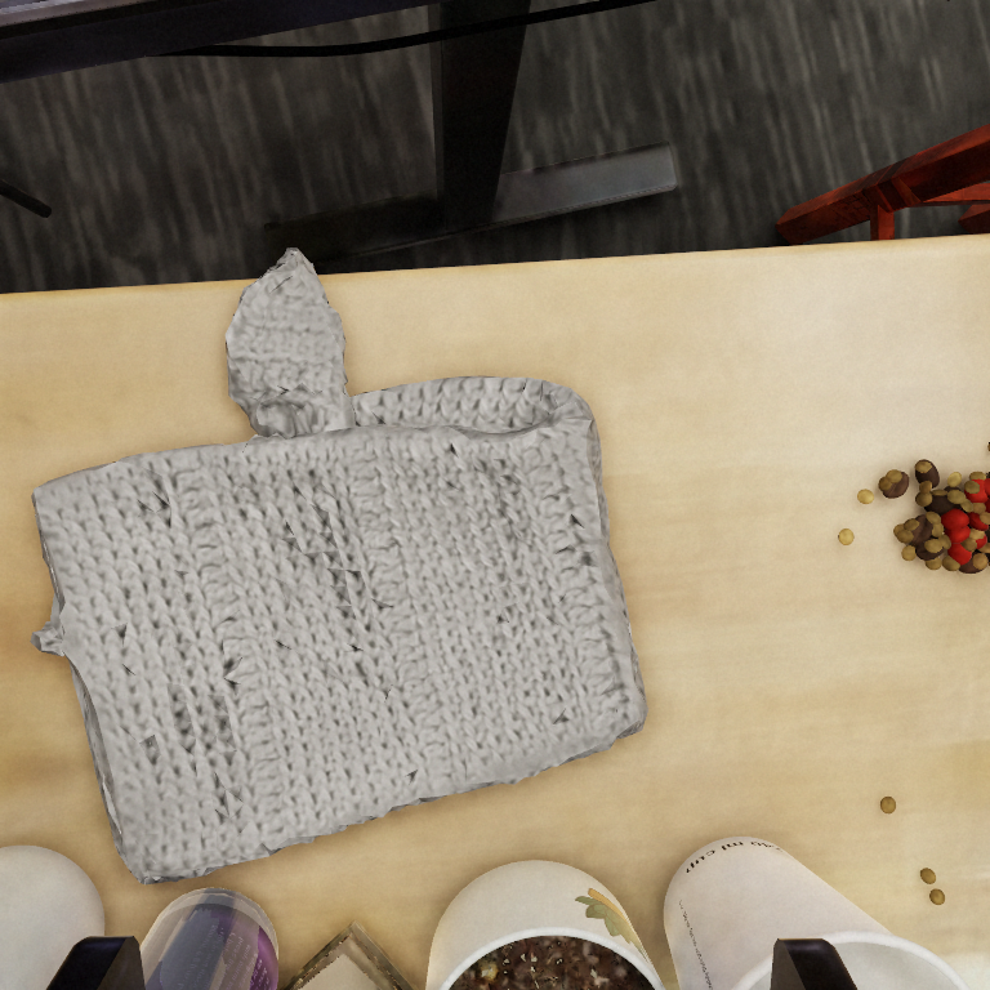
Is the target, the small white bowl near <524, 891>, left or right of where the fingers are?
Right
How far forward is the dark brown bean near <921, 527>, measured from the fingertips along where the gripper points (inches)?
8 in
Are my fingertips within 6 in of the spot at pixel <832, 661>? Yes or no?
No
What's the sideways correction so the jaws line up with the dark brown bean near <921, 527> (inches)?
6 in right
From where this photo was taken, how far away is the spot at pixel <601, 520> (inches)?
12 in
Determine if the end effector, advanced 13 in along its pointing direction, would still be short of the spot at pixel <878, 539>. Yes or no?
No
How far should I advance the hand so its fingertips are level with the small white bowl near <524, 891> (inches)?
6 in
